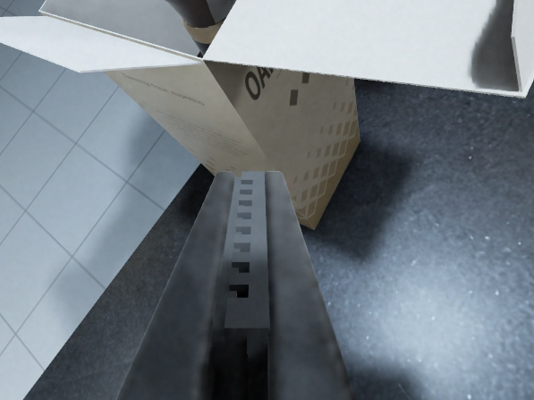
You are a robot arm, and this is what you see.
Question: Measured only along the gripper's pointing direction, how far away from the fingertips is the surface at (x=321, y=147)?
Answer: 20.9 centimeters

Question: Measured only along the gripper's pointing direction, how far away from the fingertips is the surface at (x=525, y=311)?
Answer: 16.2 centimeters

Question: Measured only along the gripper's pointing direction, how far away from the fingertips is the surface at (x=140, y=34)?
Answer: 18.4 centimeters

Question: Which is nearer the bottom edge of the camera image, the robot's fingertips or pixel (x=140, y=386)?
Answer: pixel (x=140, y=386)

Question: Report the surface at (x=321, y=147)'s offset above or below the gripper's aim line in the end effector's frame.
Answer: down: 4.9 centimeters

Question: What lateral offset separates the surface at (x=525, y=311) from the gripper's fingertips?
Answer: right: 21.1 centimeters

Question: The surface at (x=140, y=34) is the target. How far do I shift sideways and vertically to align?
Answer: left: 6.9 centimeters, then up: 2.9 centimeters

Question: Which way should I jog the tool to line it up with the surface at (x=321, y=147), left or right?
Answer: right

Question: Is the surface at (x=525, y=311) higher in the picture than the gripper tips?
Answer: no

